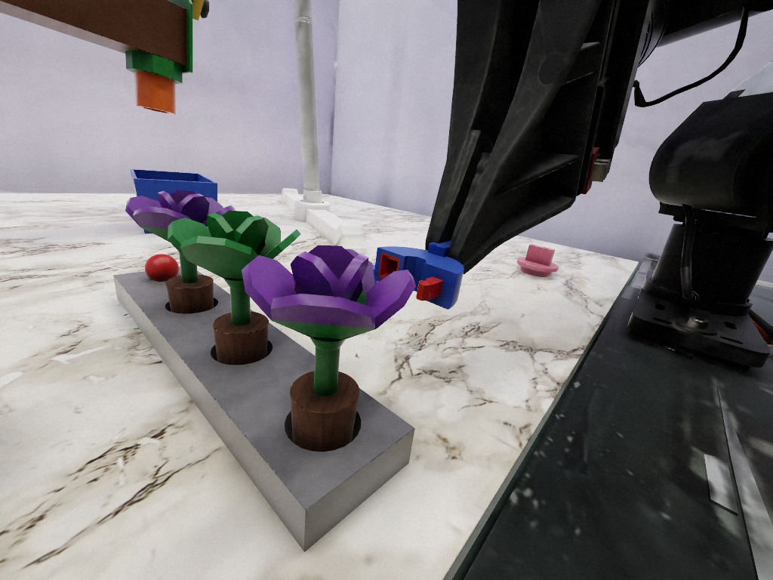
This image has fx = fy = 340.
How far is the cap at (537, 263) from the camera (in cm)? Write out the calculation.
Real size ≈ 3.4 cm
Edge pixels: (534, 276), (541, 246)
Size in pixels = sqrt((541 - 534)^2 + (276 - 246)^2) = 31 px
Depth = focal length * real size / size in pixels = 340 * 3.4 / 31 = 37.3 cm
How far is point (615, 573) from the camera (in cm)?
9.5
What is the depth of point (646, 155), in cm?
53.4
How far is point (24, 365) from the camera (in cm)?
14.9
